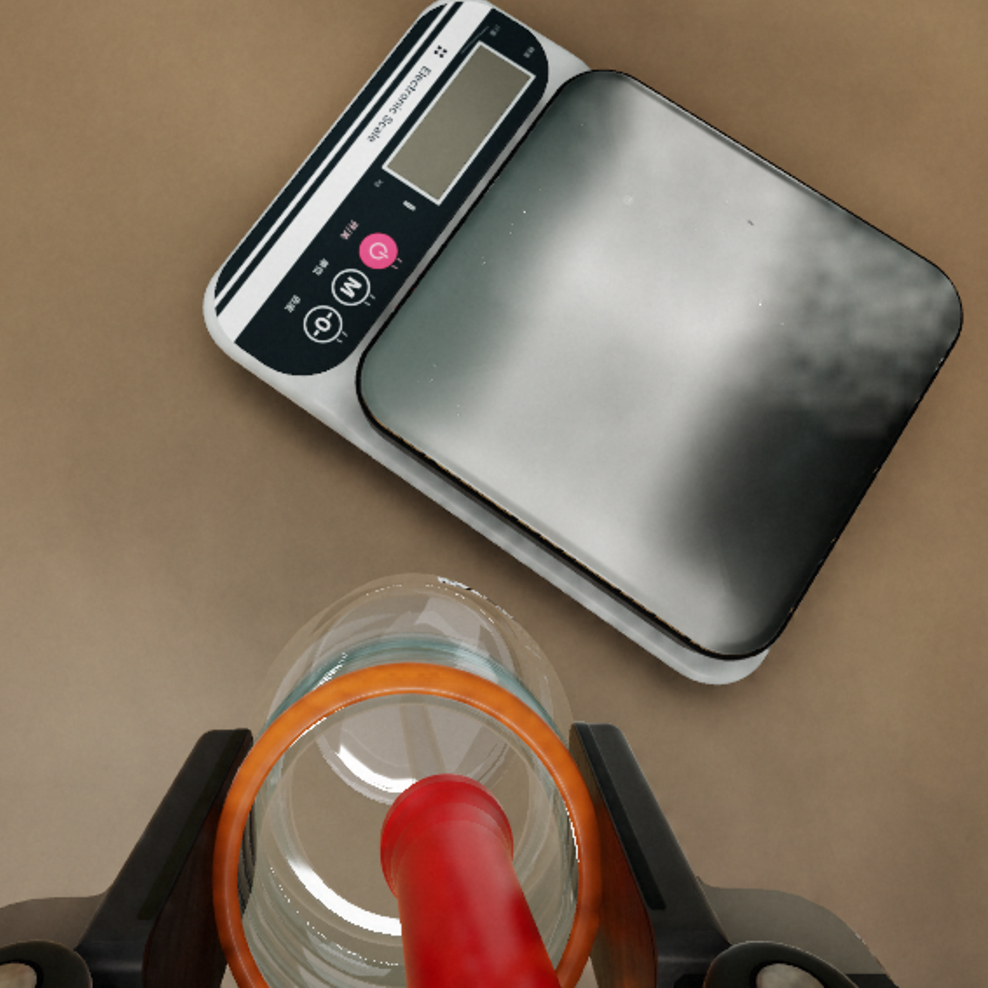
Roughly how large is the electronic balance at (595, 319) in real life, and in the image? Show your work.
Real size ≈ 19.3 cm
Edges: (328, 132), (858, 504)
Size in pixels = √((858 − 328)² + (504 − 132)²) = 648 px
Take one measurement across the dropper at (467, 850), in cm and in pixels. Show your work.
Real size ≈ 1.7 cm
Edges: (384, 877), (512, 836)
Size in pixels = √((512 − 384)² + (877 − 836)²) = 134 px
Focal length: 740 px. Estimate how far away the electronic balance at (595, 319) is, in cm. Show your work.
Depth = focal length × real size / size in pixels = 740 × 19.3 / 648 = 22.0 cm
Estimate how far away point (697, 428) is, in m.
0.211
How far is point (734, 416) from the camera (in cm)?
21.2
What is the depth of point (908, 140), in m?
0.261
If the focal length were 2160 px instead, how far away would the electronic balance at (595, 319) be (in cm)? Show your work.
Depth = focal length × real size / size in pixels = 2160 × 19.3 / 648 = 64.3 cm
